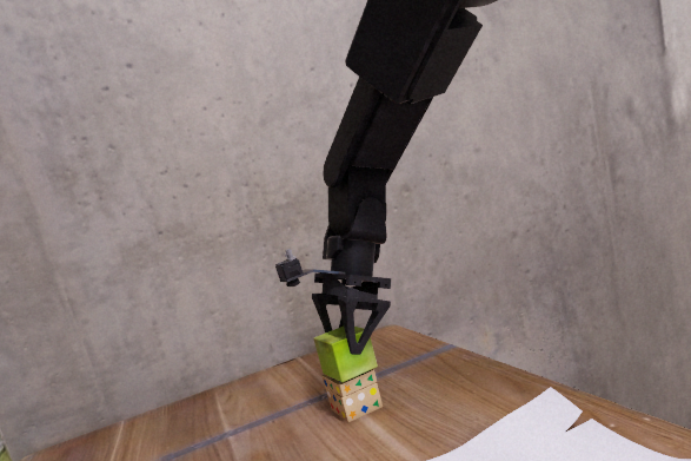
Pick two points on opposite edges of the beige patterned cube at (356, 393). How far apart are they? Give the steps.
Real size ≈ 7.3 cm
Edge pixels: (328, 400), (377, 389)
Apparent size = sqrt((377 - 328)^2 + (400 - 389)^2) = 50 px
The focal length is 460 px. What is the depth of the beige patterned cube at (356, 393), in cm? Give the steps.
Distance = focal length * real size / apparent size = 460 * 7.3 / 50 = 67.2 cm
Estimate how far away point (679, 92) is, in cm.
115.2
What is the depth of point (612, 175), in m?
1.12
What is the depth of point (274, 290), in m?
0.91
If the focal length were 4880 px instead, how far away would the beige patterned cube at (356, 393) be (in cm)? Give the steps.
Distance = focal length * real size / apparent size = 4880 * 7.3 / 50 = 712.5 cm
